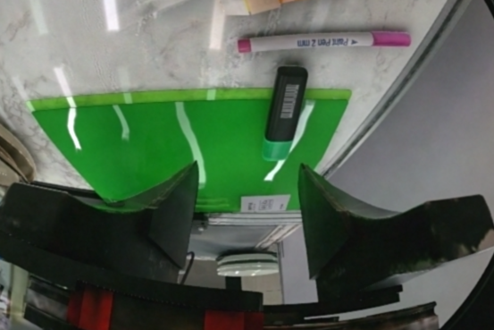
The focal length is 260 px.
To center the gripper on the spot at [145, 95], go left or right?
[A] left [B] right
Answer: [A]
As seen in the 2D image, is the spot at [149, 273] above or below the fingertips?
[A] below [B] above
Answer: [A]
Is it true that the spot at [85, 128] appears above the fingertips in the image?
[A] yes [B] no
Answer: [A]
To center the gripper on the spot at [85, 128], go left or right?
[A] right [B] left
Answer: [B]
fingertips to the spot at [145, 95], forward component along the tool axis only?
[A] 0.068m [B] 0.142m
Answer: [A]
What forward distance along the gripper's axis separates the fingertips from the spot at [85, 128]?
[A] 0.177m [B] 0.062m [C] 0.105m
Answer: [B]
